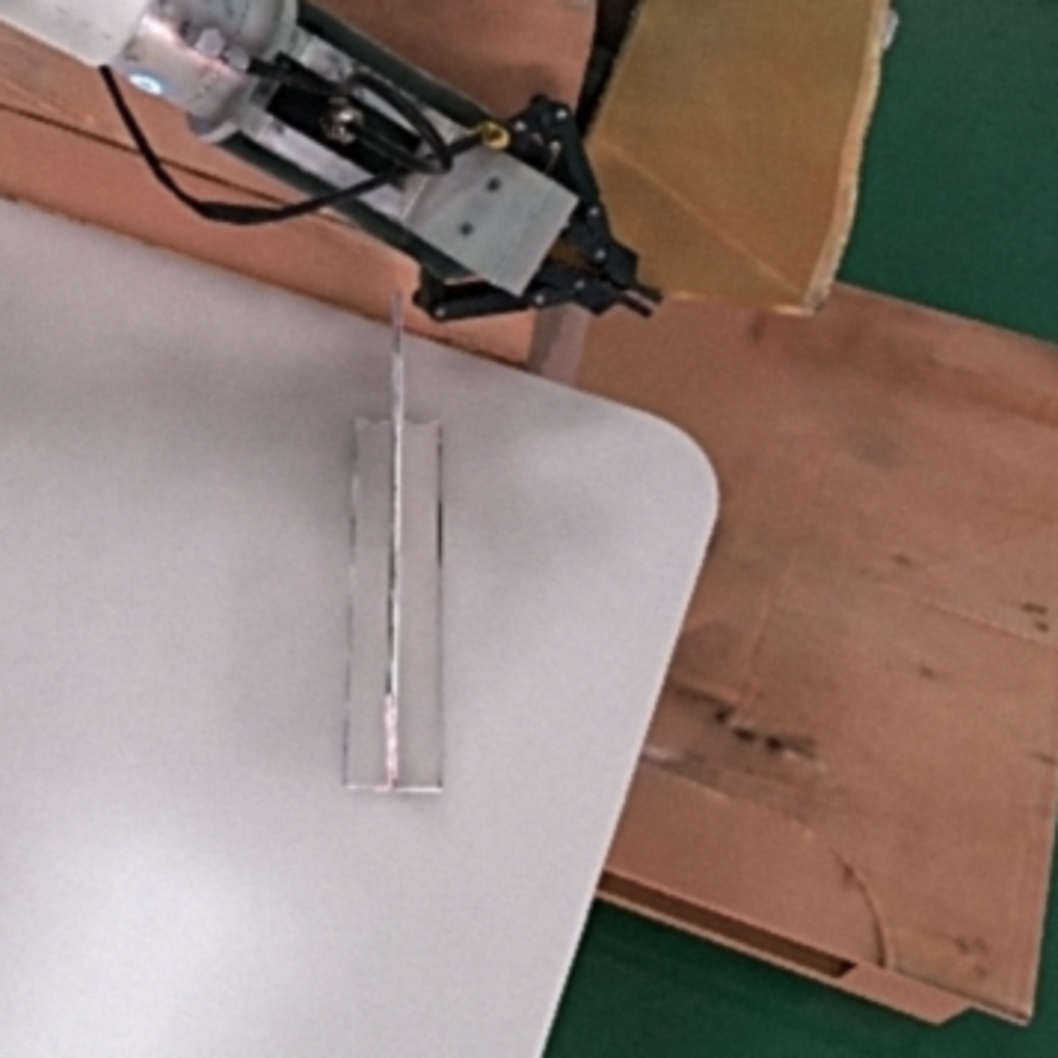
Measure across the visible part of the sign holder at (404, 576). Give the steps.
Actual size: about 19.3 cm
Edge pixels: (392, 352), (392, 788)
Size in pixels = 788 - 352 = 436 px
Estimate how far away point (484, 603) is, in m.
0.70
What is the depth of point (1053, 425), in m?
1.35
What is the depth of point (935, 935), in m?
1.10
